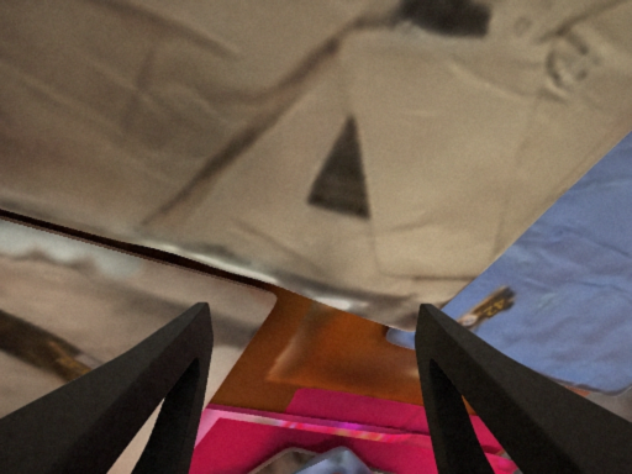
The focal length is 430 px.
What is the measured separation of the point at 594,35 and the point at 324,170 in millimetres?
106

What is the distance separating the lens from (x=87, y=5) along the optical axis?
0.122m

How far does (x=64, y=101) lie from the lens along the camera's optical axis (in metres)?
0.137

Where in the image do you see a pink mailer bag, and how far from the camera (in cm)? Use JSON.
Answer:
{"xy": [210, 416], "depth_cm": 32.5}

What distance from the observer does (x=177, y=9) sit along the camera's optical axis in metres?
0.125

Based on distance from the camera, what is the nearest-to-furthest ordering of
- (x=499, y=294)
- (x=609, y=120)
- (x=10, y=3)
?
1. (x=10, y=3)
2. (x=609, y=120)
3. (x=499, y=294)

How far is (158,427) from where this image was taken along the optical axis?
96 mm

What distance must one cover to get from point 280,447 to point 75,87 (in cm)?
32.8

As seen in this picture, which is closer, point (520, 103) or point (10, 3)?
point (10, 3)

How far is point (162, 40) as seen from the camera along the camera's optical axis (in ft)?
0.427

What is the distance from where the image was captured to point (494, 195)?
0.618ft

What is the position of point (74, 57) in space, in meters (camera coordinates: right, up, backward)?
(-0.073, 0.055, -0.130)

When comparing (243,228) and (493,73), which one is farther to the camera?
(243,228)

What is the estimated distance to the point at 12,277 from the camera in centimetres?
19.8

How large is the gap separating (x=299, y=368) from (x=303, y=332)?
0.040m

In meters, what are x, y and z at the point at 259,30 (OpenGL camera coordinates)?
(-0.017, 0.064, -0.132)

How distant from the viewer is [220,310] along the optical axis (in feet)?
0.783

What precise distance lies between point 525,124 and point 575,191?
0.096 meters
